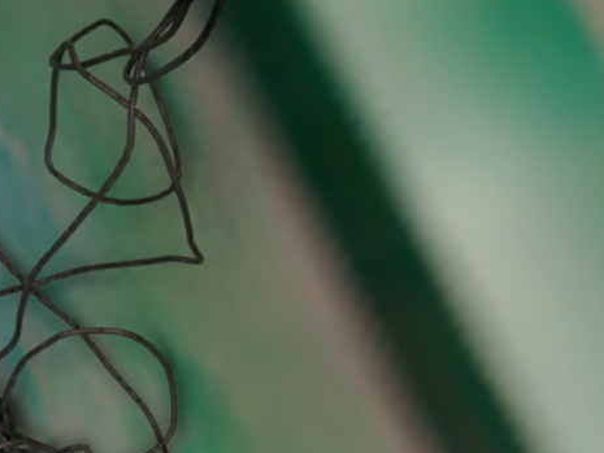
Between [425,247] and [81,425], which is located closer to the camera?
[81,425]

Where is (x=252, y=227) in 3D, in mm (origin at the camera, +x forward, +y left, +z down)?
(573, 25, 1)

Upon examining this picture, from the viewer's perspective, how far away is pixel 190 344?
550 millimetres

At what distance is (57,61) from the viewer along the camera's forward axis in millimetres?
464

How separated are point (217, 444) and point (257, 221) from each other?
0.380 ft

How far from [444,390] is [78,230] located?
19.8 cm

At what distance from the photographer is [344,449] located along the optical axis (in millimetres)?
542

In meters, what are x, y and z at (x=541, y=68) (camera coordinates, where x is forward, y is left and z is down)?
(0.622, -0.127, -0.085)

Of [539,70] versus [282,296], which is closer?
[282,296]

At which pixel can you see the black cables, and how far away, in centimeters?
[157,42], 40.9 centimeters

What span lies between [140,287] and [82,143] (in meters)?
0.09

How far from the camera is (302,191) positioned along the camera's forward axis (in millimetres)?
583

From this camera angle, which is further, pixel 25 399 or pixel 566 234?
pixel 566 234

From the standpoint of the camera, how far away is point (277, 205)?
57.9cm

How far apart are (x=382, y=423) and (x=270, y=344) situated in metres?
0.07

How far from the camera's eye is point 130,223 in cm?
56.7

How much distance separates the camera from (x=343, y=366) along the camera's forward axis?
21.85 inches

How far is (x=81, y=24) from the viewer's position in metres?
0.60
